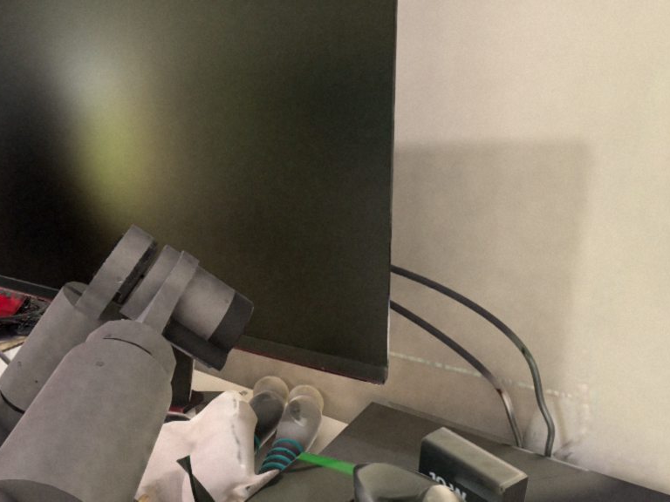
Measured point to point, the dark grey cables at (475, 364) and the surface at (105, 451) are 0.404 m apart.
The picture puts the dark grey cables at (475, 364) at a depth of 0.569 m.
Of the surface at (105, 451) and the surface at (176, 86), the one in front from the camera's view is the surface at (105, 451).
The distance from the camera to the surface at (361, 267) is 0.481 m.
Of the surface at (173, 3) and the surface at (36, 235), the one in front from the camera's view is the surface at (173, 3).
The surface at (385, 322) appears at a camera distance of 0.485 m.
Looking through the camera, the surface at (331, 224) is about 0.481 m away.
